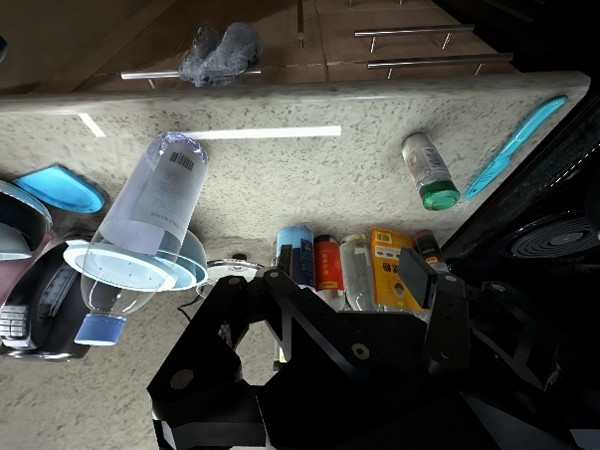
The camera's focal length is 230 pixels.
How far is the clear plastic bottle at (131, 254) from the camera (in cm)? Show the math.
Actual size ≈ 22.4 cm
Endpoints: (96, 316), (196, 141)
Apparent size = √((196 − 96)² + (316 − 141)²) = 202 px
Depth = focal length × actual size ÷ apparent size = 230 × 22.4 ÷ 202 = 25.5 cm
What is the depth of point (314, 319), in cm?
8.1
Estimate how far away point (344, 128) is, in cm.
32.4
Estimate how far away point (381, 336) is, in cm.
8.3
